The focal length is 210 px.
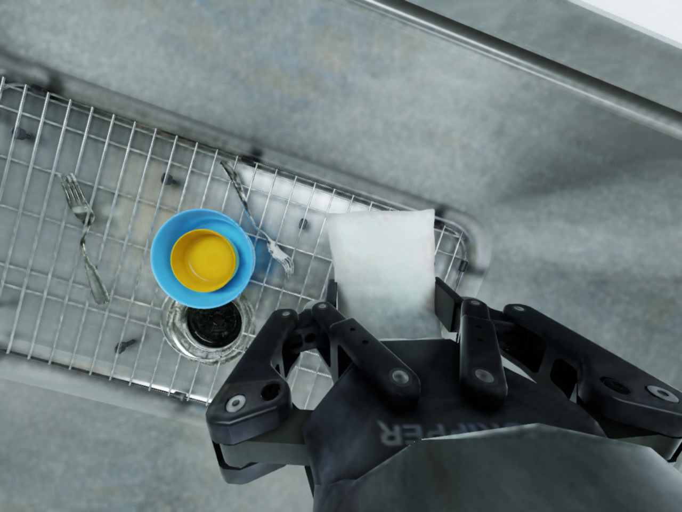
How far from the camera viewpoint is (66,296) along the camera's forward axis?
0.936 feet

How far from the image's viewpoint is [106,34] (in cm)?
16.0

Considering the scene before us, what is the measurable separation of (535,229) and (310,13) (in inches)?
10.20

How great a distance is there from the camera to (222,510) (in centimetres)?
22.3

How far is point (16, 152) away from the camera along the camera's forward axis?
0.935ft

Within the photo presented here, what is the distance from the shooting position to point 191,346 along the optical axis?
325 millimetres

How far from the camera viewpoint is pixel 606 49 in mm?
83

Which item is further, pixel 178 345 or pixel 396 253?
pixel 178 345

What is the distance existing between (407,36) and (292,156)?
204mm

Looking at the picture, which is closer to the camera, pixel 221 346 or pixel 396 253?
pixel 396 253

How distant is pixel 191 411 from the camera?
12.17 inches

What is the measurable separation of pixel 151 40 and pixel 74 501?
401 millimetres

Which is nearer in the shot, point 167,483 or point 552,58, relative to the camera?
point 552,58

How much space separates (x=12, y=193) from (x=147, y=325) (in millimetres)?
257

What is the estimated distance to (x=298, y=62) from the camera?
130 mm

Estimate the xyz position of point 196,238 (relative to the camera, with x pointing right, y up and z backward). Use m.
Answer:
(-0.188, 0.023, -0.277)

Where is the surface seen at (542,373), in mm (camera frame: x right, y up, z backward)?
(88, -51, -93)
